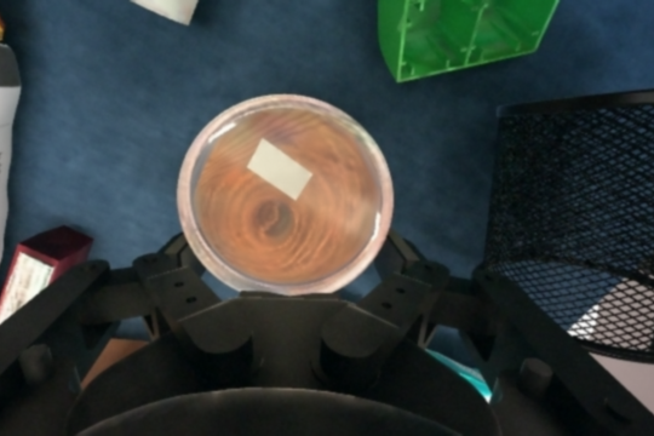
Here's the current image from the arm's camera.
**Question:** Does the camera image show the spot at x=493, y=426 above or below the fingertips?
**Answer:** In the camera image, the spot at x=493, y=426 is below the fingertips.

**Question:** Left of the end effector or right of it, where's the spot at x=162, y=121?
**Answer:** For the spot at x=162, y=121, it's left.

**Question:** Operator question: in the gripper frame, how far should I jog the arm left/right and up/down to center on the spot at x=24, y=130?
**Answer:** In the end effector's frame, pointing the fingers straight at the spot at x=24, y=130 calls for a shift of 15.7 centimetres to the left and 5.4 centimetres up.

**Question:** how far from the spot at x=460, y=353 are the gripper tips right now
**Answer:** roughly 16.8 centimetres

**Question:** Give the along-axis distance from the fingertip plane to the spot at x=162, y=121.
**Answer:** Looks like 3.2 centimetres.

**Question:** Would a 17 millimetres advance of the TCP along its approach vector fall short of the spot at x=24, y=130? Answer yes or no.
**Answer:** yes

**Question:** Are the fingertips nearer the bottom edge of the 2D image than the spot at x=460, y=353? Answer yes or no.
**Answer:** No.

